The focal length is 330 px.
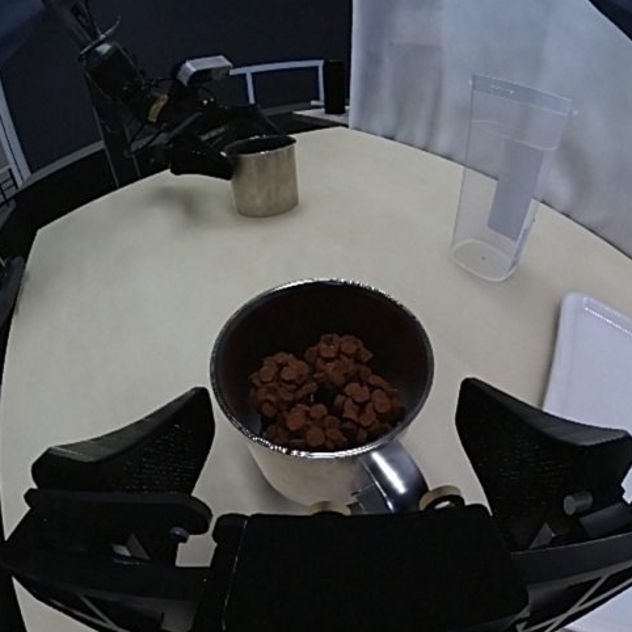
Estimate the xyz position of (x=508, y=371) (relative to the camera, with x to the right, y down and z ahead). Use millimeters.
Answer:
(132, 36, 199)

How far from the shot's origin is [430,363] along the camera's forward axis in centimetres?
11.2

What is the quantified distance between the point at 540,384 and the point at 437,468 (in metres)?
0.101

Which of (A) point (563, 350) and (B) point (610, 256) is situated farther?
(B) point (610, 256)

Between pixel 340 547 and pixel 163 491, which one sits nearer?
pixel 340 547

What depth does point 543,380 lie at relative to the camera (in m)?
0.190

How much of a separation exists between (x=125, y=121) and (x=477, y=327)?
1.655ft

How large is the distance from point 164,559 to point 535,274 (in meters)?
0.350

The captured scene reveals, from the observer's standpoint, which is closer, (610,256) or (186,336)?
(186,336)

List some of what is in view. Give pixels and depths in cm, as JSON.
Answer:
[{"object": "clear container", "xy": [493, 199], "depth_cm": 22.1}, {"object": "steel mug", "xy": [262, 163], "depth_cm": 31.6}]

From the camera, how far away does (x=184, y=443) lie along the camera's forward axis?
9.8 cm

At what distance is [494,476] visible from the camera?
87mm

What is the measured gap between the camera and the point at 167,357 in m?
0.224

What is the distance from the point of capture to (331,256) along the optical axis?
301mm

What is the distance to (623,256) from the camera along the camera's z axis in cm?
31.0

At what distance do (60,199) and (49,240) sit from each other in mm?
1027

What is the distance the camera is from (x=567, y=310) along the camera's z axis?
0.222m

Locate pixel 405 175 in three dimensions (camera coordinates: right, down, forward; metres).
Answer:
(0.133, -0.212, 0.455)
